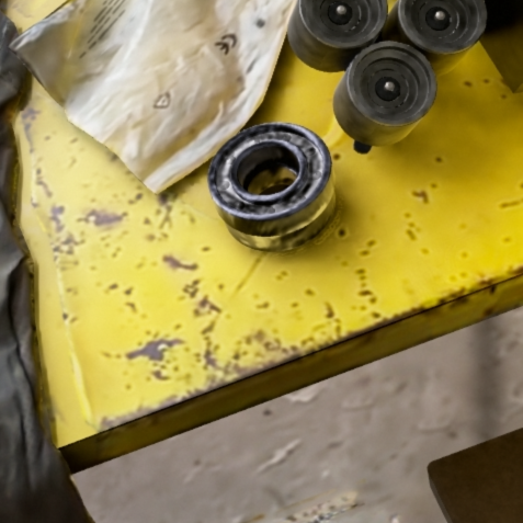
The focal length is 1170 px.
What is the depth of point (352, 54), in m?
0.50
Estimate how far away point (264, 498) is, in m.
1.01
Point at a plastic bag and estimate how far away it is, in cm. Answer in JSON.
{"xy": [171, 10], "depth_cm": 60.2}
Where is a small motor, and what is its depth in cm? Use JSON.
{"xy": [322, 12], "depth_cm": 50.2}
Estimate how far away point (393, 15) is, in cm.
50.4
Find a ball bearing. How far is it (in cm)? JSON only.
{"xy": [256, 138], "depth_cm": 52.2}
